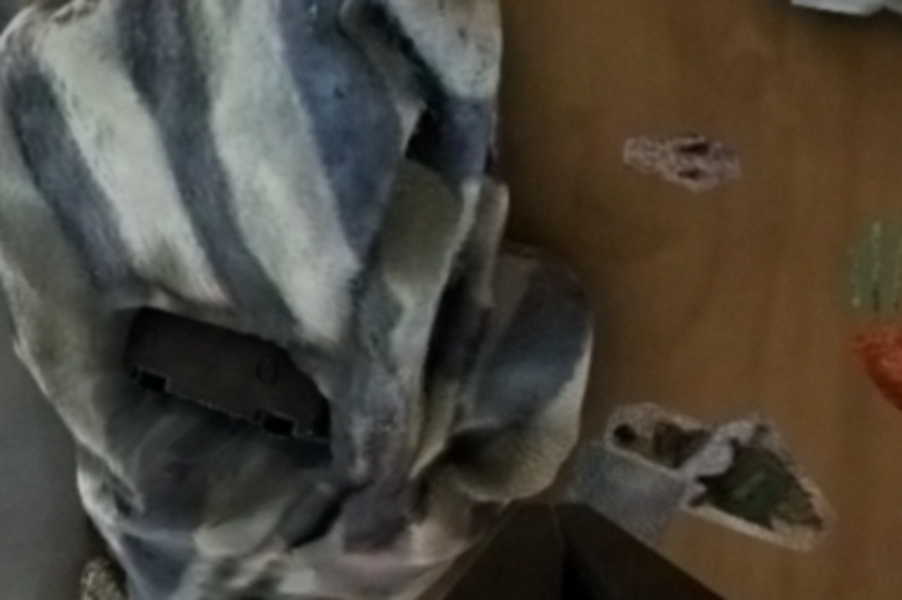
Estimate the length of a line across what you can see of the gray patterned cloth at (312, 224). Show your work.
Real size ≈ 14.2 cm
Opposite edges: (9, 318), (503, 166)
Size in pixels = √((503 − 9)² + (318 − 166)²) = 517 px
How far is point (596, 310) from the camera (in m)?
0.24
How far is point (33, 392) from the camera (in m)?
1.17
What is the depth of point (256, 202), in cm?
19.6
